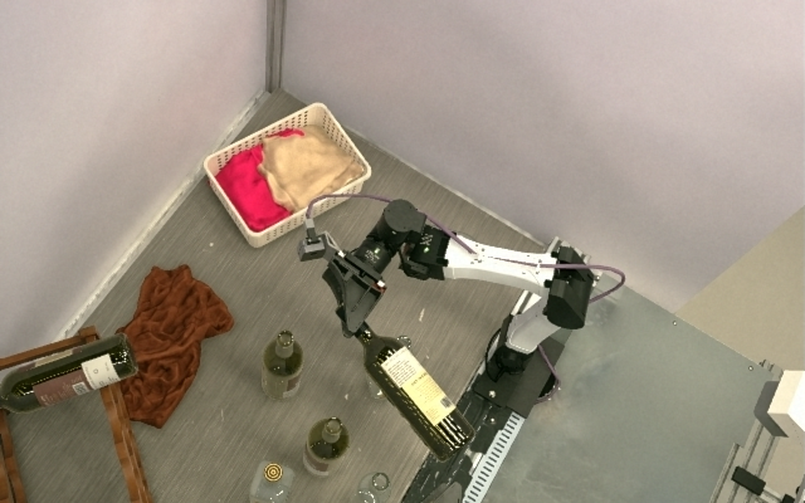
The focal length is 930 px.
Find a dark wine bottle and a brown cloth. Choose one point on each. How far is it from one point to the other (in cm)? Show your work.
Dark wine bottle: pixel (406, 374), depth ≈ 143.4 cm
Brown cloth: pixel (162, 374), depth ≈ 177.4 cm
Difference in the image plane ≈ 46.6 cm
Depth difference = 177.4 − 143.4 = 34.0 cm
Total distance = √(difference in the image plane² + depth difference²) = √(46.6² + 34.0²) = 57.7 cm
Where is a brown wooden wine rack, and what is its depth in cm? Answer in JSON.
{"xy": [130, 469], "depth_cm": 148.5}
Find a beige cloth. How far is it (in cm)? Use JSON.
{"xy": [287, 165], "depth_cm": 191.8}
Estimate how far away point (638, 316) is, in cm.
199.5
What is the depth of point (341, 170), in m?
1.954
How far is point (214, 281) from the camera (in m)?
1.891
